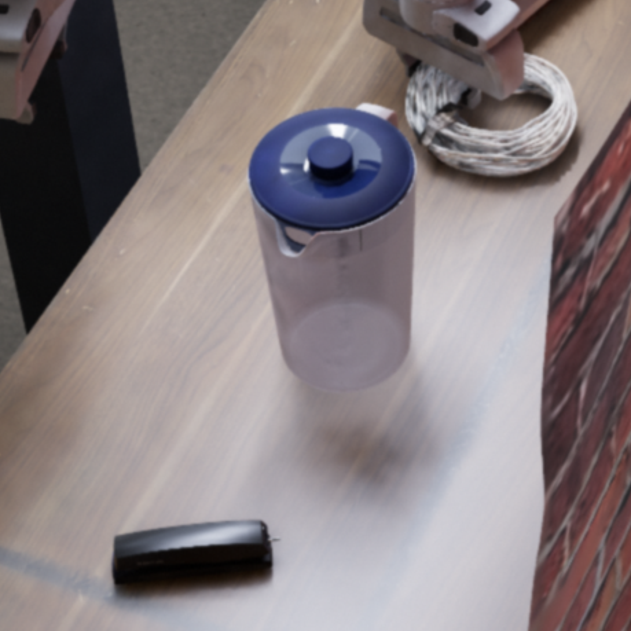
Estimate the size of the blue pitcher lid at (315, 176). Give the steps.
Real size ≈ 15.8 cm
Edges: (260, 204), (402, 133)
Size in pixels = √((402 - 260)² + (204 - 133)²) = 159 px
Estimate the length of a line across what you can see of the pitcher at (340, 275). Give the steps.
Real size ≈ 14.4 cm
Edges: (268, 286), (413, 265)
Size in pixels = √((413 - 268)² + (286 - 265)²) = 147 px
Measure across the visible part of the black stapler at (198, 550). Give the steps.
Real size ≈ 15.4 cm
Edges: (111, 559), (272, 543)
Size in pixels = √((272 - 111)² + (559 - 543)²) = 162 px
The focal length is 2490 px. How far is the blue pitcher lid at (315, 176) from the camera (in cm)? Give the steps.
Distance from the camera = focal length × real size / size in pixels = 2490 × 15.8 / 159 = 247.4 cm
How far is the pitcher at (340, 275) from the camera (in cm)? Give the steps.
Distance from the camera = focal length × real size / size in pixels = 2490 × 14.4 / 147 = 243.9 cm
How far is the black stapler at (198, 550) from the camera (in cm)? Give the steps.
Distance from the camera = focal length × real size / size in pixels = 2490 × 15.4 / 162 = 236.7 cm
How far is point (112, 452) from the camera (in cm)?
251.3
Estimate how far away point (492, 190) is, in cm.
270.6
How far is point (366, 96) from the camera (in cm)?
281.7
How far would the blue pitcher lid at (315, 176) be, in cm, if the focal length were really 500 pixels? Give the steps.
Distance from the camera = focal length × real size / size in pixels = 500 × 15.8 / 159 = 49.7 cm
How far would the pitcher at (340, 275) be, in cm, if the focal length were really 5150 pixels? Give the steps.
Distance from the camera = focal length × real size / size in pixels = 5150 × 14.4 / 147 = 504.5 cm
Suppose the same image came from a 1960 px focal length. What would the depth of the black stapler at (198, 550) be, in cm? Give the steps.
Distance from the camera = focal length × real size / size in pixels = 1960 × 15.4 / 162 = 186.3 cm
